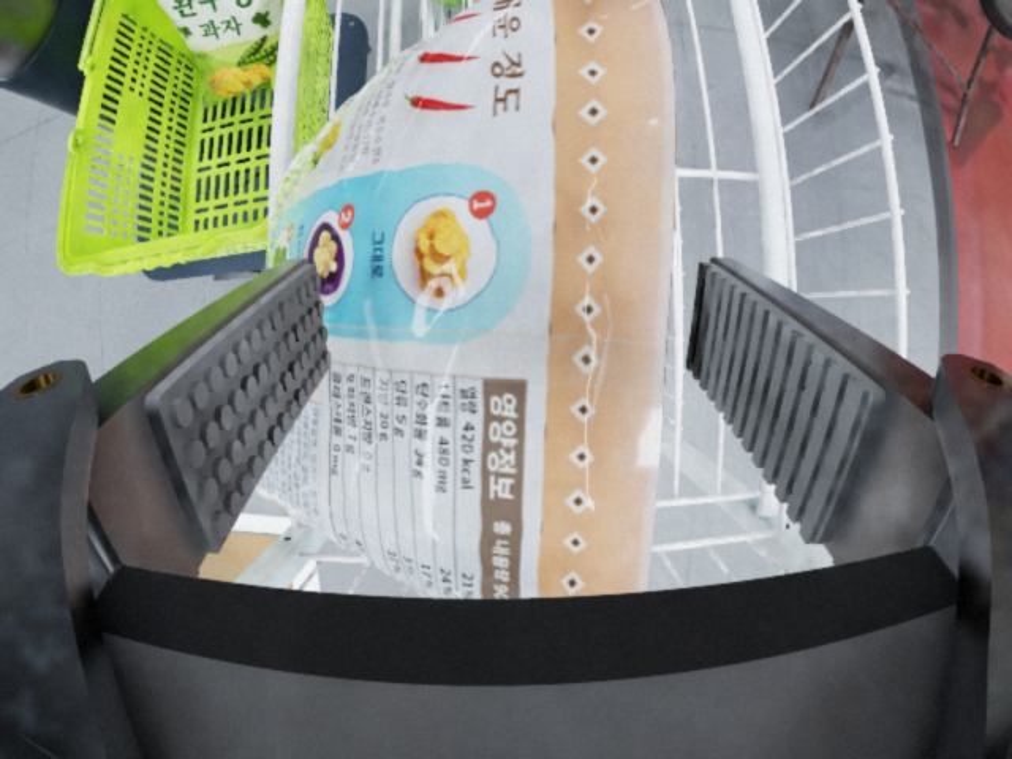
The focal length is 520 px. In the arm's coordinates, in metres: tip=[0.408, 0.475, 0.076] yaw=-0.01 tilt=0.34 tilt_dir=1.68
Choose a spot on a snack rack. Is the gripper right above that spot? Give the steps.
Snack rack: pixel (761, 95)
Spot straight below the gripper: (514, 306)
Gap right in the image ≈ 0.126 m
Gap up in the image ≈ 0.114 m
Image right, in the arm's axes = (cos(yaw), sin(yaw)) = (cos(-0.01), sin(-0.01)) = (1.000, -0.010)
Image up, in the arm's axes = (-sin(yaw), cos(yaw)) = (0.010, 1.000)
Move = gap right · image right + gap up · image up = 0.126 · (1.000, -0.010) + 0.114 · (0.010, 1.000) = (0.127, 0.113) m
New position = tip + move = (0.408, 0.475) + (0.127, 0.113) = (0.535, 0.588) m
Distance to move = √(0.127² + 0.113²) = 0.170 m
Lined up (within 0.02 m)? 0.170 ≥ 0.02, so no
